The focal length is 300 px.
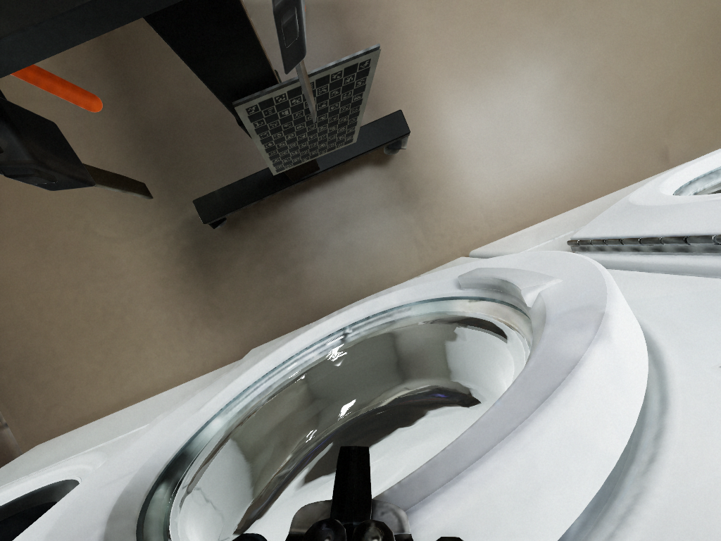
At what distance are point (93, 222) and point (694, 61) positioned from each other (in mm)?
1857

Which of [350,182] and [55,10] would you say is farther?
[350,182]

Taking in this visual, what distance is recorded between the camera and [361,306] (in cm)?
53.4

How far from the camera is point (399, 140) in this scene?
81.7 centimetres

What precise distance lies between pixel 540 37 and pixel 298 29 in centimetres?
105.0

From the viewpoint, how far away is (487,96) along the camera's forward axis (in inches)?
34.78

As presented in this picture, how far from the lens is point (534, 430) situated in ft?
0.387

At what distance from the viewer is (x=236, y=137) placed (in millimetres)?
883

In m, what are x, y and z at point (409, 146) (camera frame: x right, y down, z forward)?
(0.146, -0.370, 0.891)

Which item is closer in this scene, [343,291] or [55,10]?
[55,10]

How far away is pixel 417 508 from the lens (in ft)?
0.350

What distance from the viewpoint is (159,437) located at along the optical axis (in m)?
0.342

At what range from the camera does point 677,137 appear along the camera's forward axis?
2.946 feet

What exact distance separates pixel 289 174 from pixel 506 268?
1.839 feet

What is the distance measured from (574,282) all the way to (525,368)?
107 mm

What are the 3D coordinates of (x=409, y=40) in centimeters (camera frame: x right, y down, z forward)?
(14.3, -67.2, 87.0)

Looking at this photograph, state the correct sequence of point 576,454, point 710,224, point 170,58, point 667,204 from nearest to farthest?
point 576,454, point 710,224, point 667,204, point 170,58
